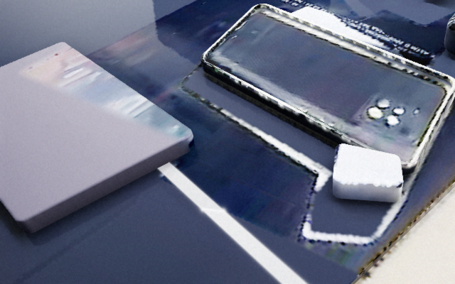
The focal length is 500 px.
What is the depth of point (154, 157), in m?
0.29
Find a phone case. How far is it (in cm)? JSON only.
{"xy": [272, 72], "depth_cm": 33.3}
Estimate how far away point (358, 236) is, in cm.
24.3
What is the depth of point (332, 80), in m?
0.32
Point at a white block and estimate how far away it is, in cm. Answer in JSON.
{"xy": [378, 172], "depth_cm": 25.1}
